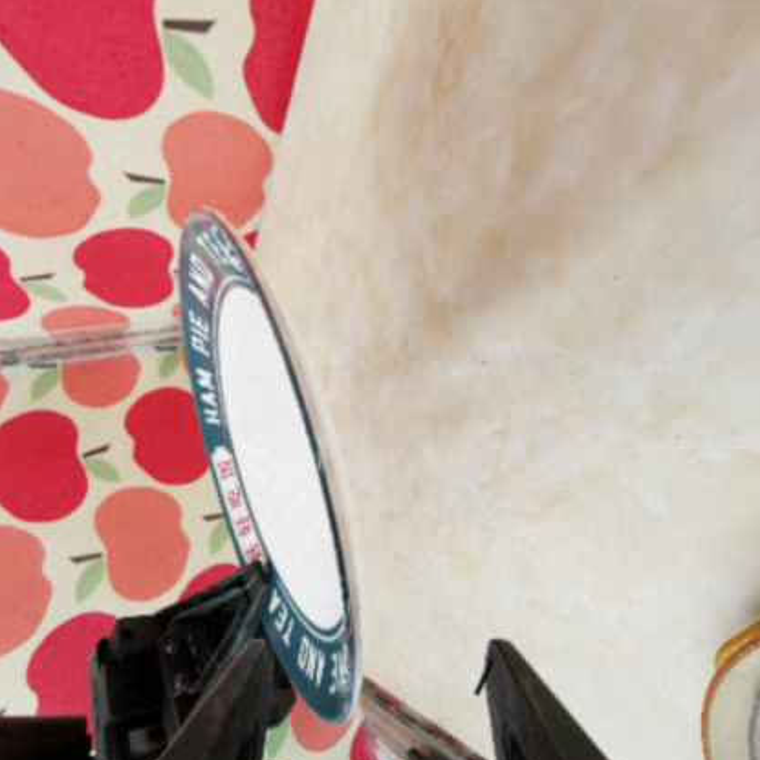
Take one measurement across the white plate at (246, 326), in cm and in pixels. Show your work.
Physical size ≈ 13.8 cm
Edges: (206, 207), (347, 721)
Apparent size = √((347 - 206)² + (721 - 207)²) = 533 px
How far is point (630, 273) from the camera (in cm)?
19.6
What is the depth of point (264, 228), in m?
0.600
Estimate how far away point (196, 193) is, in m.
0.539
